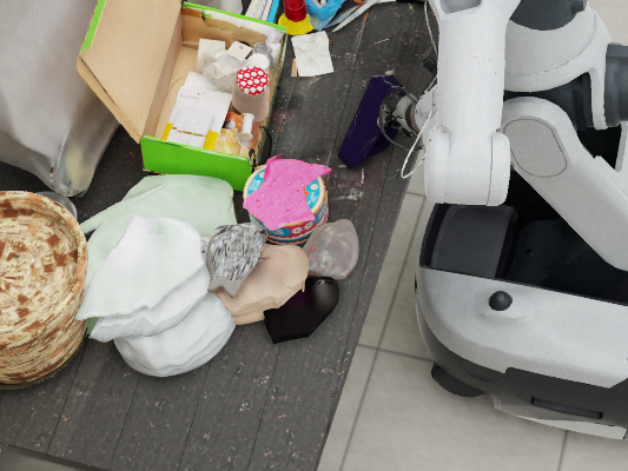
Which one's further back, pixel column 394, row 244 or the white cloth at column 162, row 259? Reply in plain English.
That would be pixel column 394, row 244.
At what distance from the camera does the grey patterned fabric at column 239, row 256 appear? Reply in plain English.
Close to 2.07 m.
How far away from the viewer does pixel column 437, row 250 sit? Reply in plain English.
Close to 2.79 m.
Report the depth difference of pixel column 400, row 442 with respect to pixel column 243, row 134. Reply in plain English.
Approximately 0.49 m.
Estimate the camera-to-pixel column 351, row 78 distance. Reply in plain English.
Close to 2.41 m.
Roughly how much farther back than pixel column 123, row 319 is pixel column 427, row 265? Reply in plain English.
By about 0.72 m.
